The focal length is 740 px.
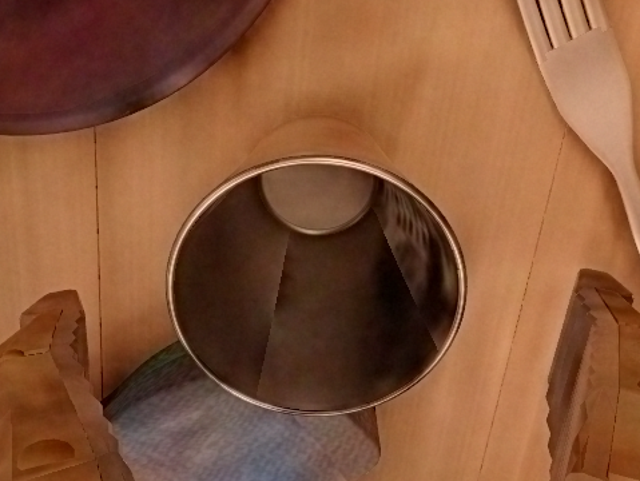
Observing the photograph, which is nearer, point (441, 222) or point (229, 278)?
point (441, 222)

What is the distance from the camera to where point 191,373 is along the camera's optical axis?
248mm

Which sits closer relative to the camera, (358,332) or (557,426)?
(557,426)

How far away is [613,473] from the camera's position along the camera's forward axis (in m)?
0.082

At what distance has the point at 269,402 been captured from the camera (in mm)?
189

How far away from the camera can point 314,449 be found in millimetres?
256

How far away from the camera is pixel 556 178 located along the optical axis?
24.5cm

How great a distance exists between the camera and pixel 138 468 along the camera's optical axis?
26.0 centimetres

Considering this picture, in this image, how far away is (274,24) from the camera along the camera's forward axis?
0.222m

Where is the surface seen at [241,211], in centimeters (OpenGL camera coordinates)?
(-2.4, 0.9, -22.5)

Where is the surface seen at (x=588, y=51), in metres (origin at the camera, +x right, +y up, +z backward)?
(0.081, 0.057, -0.223)

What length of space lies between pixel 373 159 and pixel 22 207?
0.138m

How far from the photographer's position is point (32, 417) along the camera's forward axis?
0.099 m

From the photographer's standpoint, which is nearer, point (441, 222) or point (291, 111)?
point (441, 222)

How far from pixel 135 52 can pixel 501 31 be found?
10.9cm

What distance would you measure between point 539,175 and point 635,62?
0.045 metres

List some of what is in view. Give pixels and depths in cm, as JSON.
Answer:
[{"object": "fork", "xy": [568, 68], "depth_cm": 22.5}, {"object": "metal container", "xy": [309, 251], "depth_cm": 24.3}]

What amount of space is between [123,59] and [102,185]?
6.2cm
